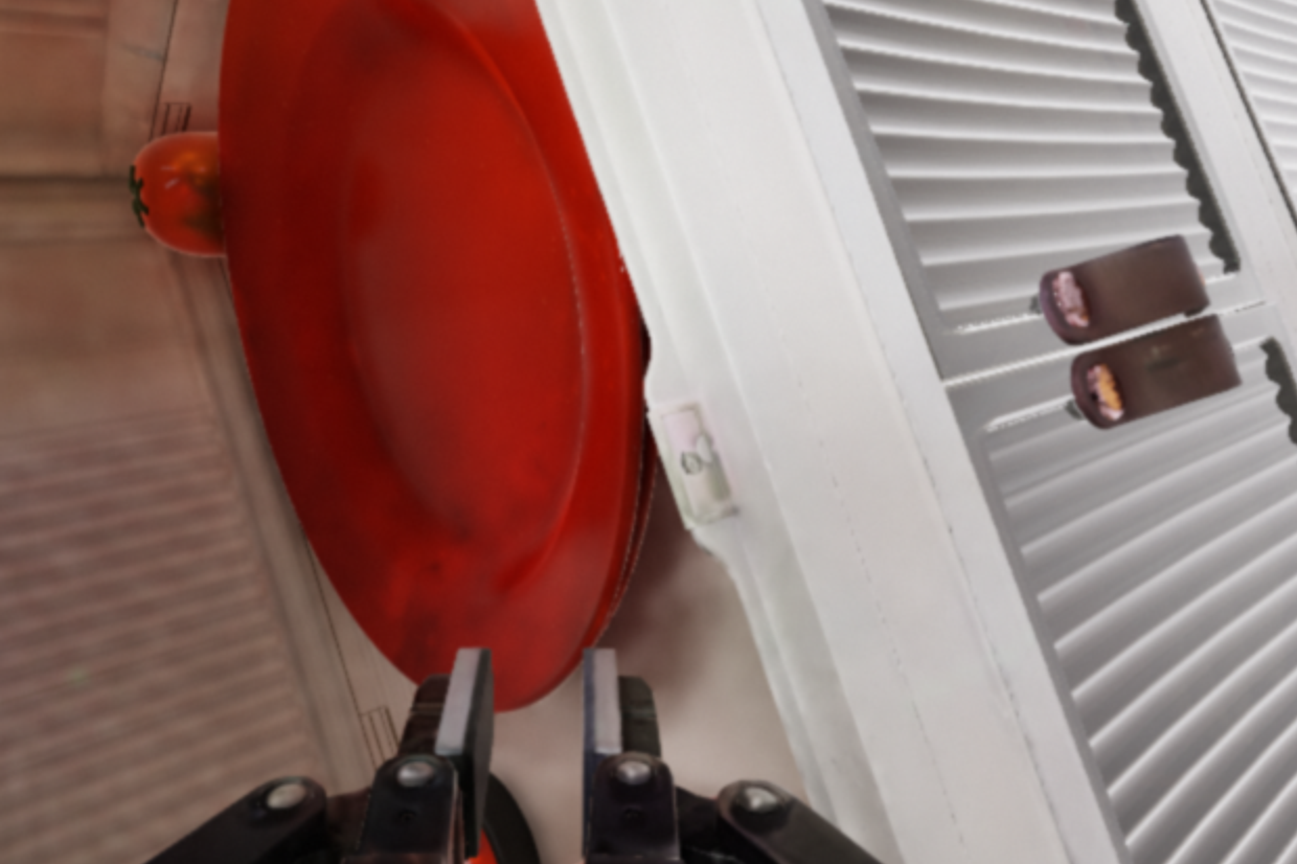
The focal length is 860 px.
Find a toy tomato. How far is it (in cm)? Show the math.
Position in the image: (164, 183)
Opposite edges: (170, 134), (179, 250)
Size in the image = √((179 - 170)² + (250 - 134)²) = 116 px
Actual size ≈ 4.7 cm
Distance from the camera = focal length × actual size / size in the image = 860 × 4.7 / 116 = 34.8 cm
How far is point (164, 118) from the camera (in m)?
0.364
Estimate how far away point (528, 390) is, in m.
0.260
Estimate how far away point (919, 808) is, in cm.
15.1
